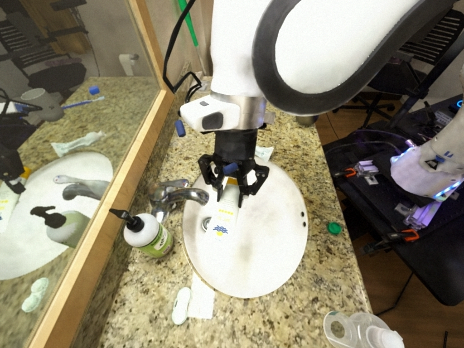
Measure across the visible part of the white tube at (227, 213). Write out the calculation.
True size: about 5.0 cm
Edges: (214, 209), (237, 217)
Apparent size = sqrt((237 - 214)^2 + (217 - 209)^2) = 24 px
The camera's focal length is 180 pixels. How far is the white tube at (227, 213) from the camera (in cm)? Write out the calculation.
Depth = focal length * true size / apparent size = 180 * 5.0 / 24 = 37.5 cm
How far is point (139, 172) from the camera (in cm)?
48.1
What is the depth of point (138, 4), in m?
0.456
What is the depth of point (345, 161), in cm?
75.0
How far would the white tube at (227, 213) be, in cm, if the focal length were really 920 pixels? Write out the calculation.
Depth = focal length * true size / apparent size = 920 * 5.0 / 24 = 191.7 cm
